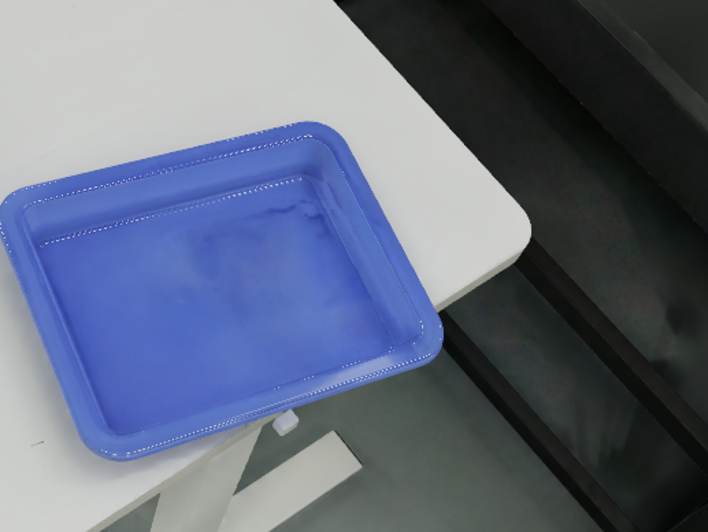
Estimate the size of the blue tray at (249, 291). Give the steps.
True size ≈ 32.3 cm
Edge pixels: (38, 336), (388, 222)
Size in pixels = sqrt((388 - 38)^2 + (336 - 222)^2) = 368 px
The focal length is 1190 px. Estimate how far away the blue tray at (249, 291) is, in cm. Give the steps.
Distance = focal length * true size / size in pixels = 1190 * 32.3 / 368 = 104.4 cm
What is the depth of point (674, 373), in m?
2.029
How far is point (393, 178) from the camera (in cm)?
113.0
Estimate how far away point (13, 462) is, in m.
0.933
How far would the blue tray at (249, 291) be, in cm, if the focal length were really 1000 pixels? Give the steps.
Distance = focal length * true size / size in pixels = 1000 * 32.3 / 368 = 87.8 cm
